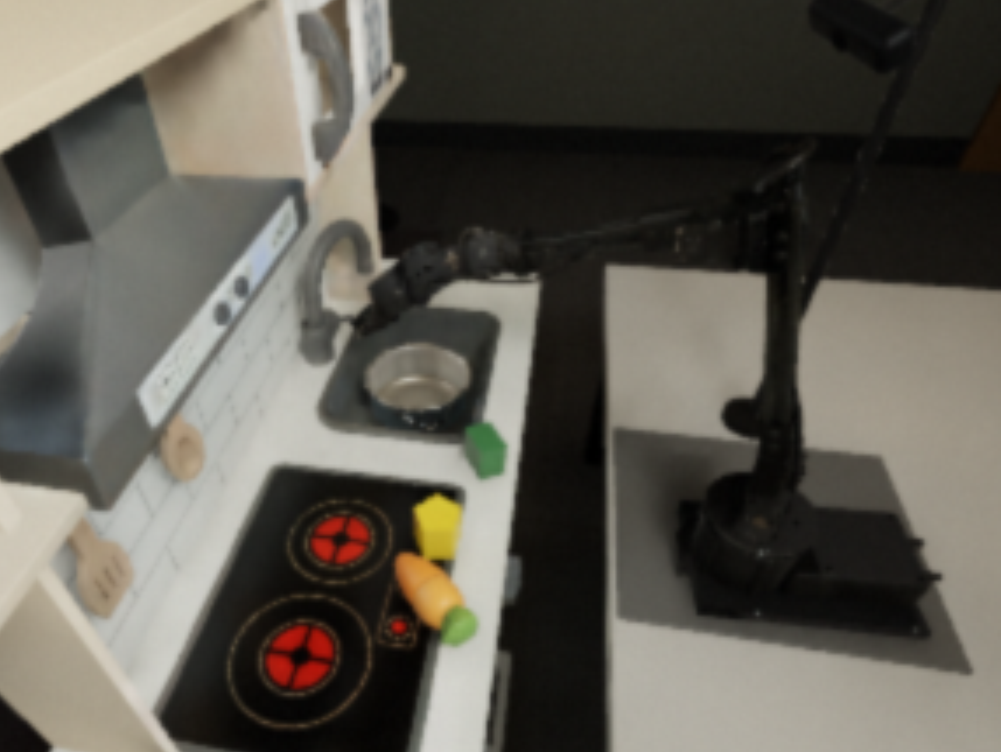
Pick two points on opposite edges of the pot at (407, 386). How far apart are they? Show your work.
True span: about 11.9 cm
Opposite edges: (368, 388), (465, 388)
Apparent span = 465 - 368 = 97 px
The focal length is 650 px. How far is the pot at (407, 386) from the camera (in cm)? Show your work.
Depth = focal length * true span / apparent span = 650 * 11.9 / 97 = 79.7 cm
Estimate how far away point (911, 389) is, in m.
0.88
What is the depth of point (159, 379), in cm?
29.8
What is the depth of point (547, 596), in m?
1.16
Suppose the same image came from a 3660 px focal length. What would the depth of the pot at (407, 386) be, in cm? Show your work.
Depth = focal length * true span / apparent span = 3660 * 11.9 / 97 = 449.0 cm
